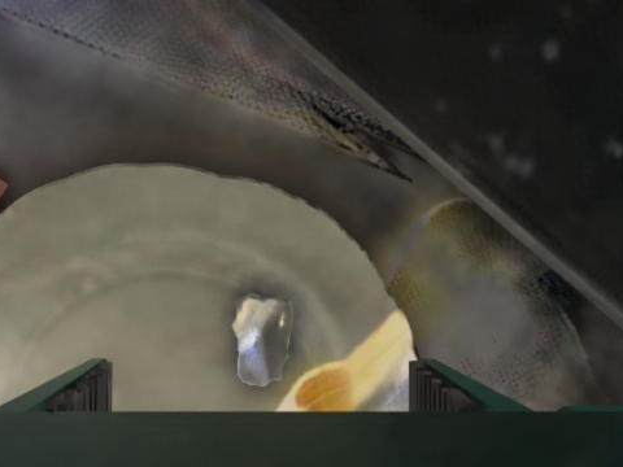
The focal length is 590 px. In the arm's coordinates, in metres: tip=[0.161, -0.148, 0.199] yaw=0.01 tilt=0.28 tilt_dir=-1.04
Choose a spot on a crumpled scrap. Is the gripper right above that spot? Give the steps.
Crumpled scrap: at (255, 313)
Where the gripper would land: (228, 285)
Gap right in the picture ≈ 0.011 m
Gap up in the picture ≈ -0.009 m
Picture right, in the arm's axes = (cos(yaw), sin(yaw)) = (cos(0.01), sin(0.01)) = (1.000, 0.010)
Picture up, in the arm's axes = (-sin(yaw), cos(yaw)) = (-0.010, 1.000)
Move = gap right × picture right + gap up × picture up = 0.011 × (1.000, 0.010) + (-0.009) × (-0.010, 1.000) = (0.011, -0.009) m
New position = tip + move = (0.161, -0.148) + (0.011, -0.009) = (0.172, -0.157) m
Length of the move = √(0.011² + (-0.009)²) = 0.014 m
Lined up (within 0.02 m)? 0.014 < 0.02, so yes
